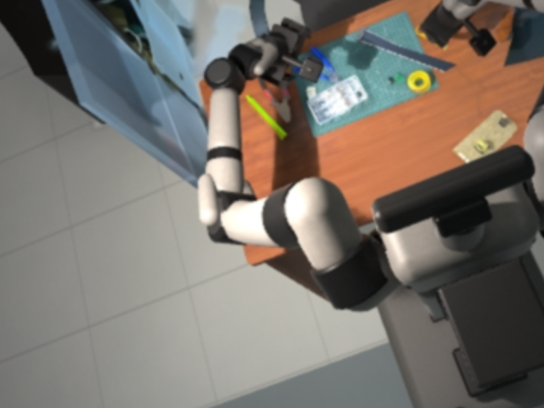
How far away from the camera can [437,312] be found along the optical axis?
105.2 centimetres

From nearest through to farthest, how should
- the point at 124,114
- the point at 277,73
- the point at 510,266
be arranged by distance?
the point at 510,266
the point at 277,73
the point at 124,114

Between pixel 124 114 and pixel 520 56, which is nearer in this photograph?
pixel 520 56

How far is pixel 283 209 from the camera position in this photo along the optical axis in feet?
2.680

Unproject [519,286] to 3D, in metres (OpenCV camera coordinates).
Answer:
(0.298, 0.099, 0.732)

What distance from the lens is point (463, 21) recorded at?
47.70 inches

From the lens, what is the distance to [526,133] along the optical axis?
0.708 meters

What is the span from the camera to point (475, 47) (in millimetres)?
1225

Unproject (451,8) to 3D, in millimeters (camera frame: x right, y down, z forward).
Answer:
(348, -380, 1178)

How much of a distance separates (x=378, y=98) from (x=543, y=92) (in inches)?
26.83

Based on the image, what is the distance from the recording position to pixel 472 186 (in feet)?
2.113

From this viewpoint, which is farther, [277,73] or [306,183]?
[277,73]

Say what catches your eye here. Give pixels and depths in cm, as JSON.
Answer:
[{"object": "green cutting mat", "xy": [389, 98], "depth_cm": 138.2}, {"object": "light blue panel", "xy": [118, 76], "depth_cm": 165.3}, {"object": "beige circuit board", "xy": [487, 144], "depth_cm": 126.4}, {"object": "clear parts box", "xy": [346, 92], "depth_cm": 141.4}]

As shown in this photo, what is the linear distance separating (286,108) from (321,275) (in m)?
0.707

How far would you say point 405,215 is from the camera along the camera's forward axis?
660 millimetres

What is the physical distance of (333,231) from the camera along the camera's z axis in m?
0.794

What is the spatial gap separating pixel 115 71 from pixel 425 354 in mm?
1136

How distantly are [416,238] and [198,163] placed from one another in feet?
4.186
